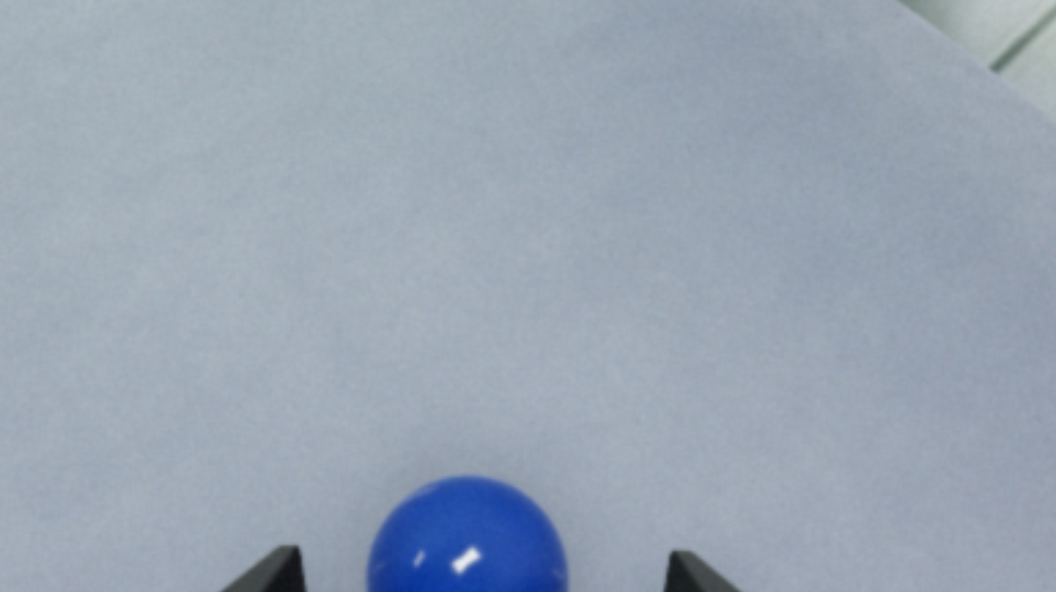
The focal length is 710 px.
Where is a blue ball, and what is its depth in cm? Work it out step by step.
Pixel: (451, 568)
Opposite edges: (364, 581), (570, 581)
Size in the image = 570 − 364 = 206 px
Physical size ≈ 3.3 cm
Depth = focal length × physical size ÷ size in the image = 710 × 3.3 ÷ 206 = 11.4 cm
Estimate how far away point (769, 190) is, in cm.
17.5
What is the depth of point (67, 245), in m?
0.171
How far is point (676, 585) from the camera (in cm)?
10.0
